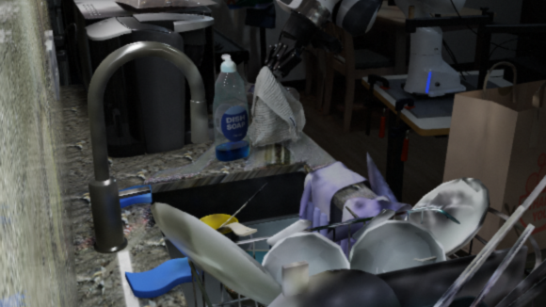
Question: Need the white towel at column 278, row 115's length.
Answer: 18.7 centimetres.

